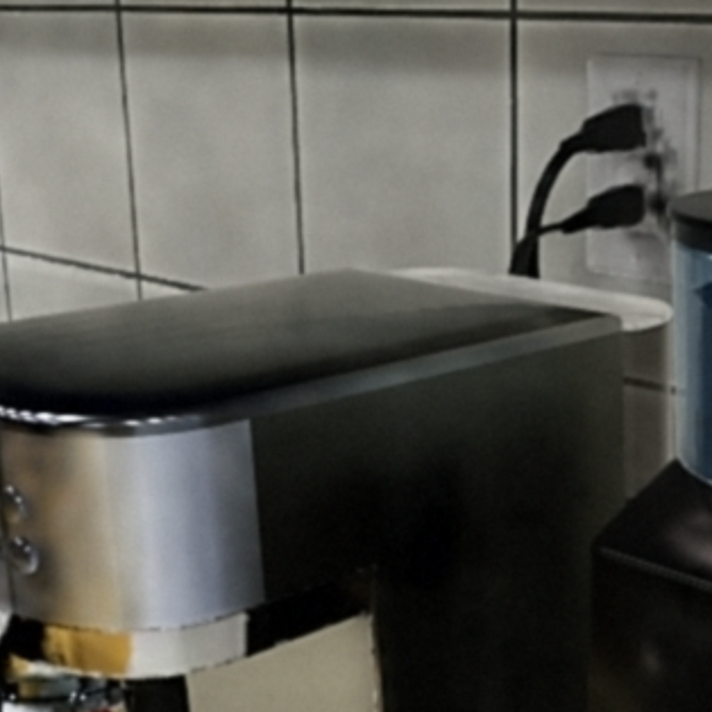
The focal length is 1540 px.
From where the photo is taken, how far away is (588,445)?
589 mm

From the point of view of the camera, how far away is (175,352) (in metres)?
0.52

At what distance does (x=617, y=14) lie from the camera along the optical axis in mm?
837

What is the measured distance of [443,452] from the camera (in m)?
0.54

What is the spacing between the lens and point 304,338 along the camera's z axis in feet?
1.76

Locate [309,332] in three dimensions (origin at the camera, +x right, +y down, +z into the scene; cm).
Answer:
(-1.6, -0.8, 54.7)

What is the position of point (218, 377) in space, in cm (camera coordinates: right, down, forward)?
(-4.2, 0.7, 49.1)

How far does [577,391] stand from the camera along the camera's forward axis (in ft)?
1.90

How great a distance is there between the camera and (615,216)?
2.669ft

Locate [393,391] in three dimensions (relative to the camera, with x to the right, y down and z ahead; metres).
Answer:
(0.013, 0.012, 0.518)

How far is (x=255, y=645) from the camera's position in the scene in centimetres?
49.4

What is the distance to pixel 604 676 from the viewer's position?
529mm

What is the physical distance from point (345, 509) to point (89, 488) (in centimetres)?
8.7
